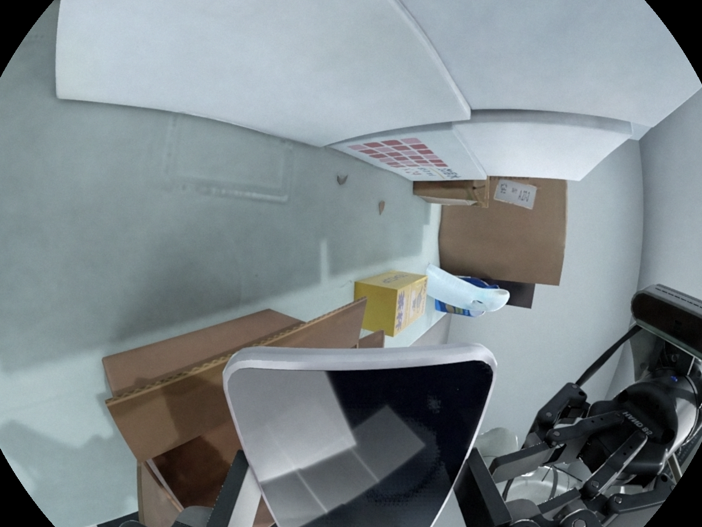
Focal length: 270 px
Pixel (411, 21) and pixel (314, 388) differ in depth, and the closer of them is pixel (314, 388).
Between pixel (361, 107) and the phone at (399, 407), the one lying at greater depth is pixel (361, 107).
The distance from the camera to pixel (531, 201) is 69.8 cm.
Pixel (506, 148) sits 33.3 cm from the camera.
